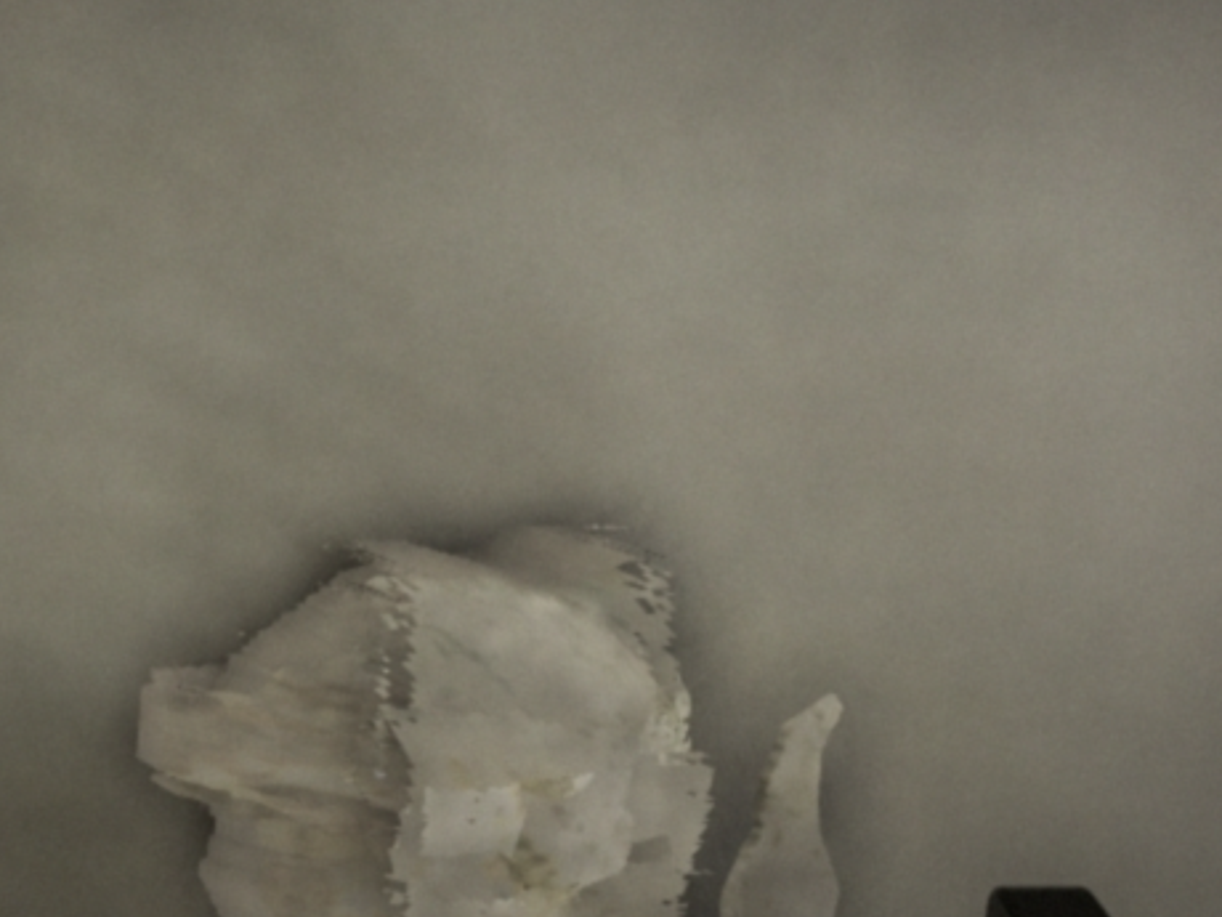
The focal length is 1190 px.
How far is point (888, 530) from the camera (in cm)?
12.2
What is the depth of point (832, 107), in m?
0.12
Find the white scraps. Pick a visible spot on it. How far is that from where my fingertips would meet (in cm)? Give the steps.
Where the fingertips would meet: at (436, 882), depth ≈ 10.6 cm
White scraps: at (341, 777), depth ≈ 11.1 cm
Ahead = object depth - fingertip depth = 11.1 - 10.6 = 0.5 cm
Right of the fingertips ≈ -0.9 cm
Down from the fingertips ≈ -0.7 cm
Total distance = sqrt(ahead^2 + right^2 + down^2) = sqrt(0.5^2 + (-0.9)^2 + (-0.7)^2) = 1.2 cm
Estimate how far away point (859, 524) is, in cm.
12.1
